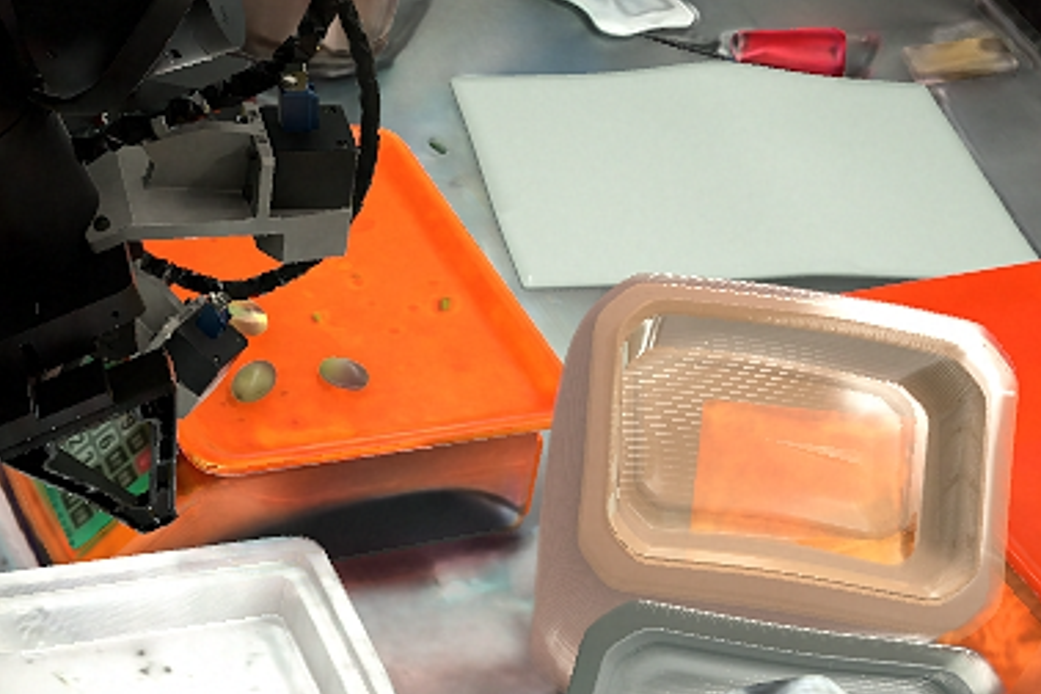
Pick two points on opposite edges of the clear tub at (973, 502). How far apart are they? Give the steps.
Actual span ≈ 20.4 cm
Edge pixels: (586, 426), (1010, 491)
Apparent span = √((1010 - 586)² + (491 - 426)²) = 429 px
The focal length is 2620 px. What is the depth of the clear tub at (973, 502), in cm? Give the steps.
Depth = focal length × actual span / apparent span = 2620 × 20.4 / 429 = 124.6 cm
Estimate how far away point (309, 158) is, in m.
0.87
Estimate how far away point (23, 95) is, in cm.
82.9
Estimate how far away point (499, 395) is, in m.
1.45
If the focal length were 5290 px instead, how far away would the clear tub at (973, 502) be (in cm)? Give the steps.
Depth = focal length × actual span / apparent span = 5290 × 20.4 / 429 = 251.6 cm
